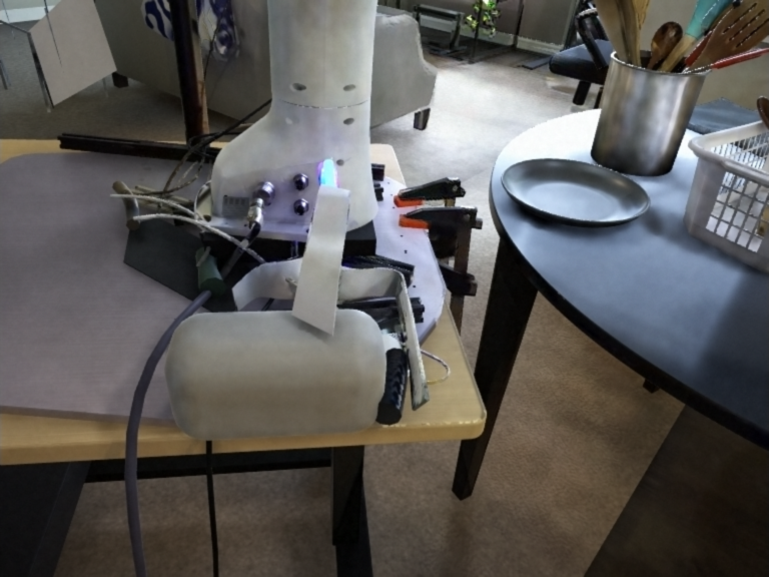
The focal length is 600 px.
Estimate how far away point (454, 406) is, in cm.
55.2
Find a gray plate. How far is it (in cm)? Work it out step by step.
Location: (558, 191)
Edge pixels: (500, 178), (648, 208)
Size in the image = √((648 − 500)² + (208 − 178)²) = 151 px
Actual size ≈ 20.0 cm
Distance = focal length × actual size / size in the image = 600 × 20.0 / 151 = 79.5 cm
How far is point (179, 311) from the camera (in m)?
0.628
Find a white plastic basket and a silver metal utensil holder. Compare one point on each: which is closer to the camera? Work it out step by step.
White plastic basket: pixel (702, 213), depth ≈ 75.8 cm
Silver metal utensil holder: pixel (628, 136), depth ≈ 91.4 cm
Depths: 75.8 < 91.4
Closer to the camera: white plastic basket
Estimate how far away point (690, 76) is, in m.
0.847
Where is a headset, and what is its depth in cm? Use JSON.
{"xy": [251, 355], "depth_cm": 44.1}
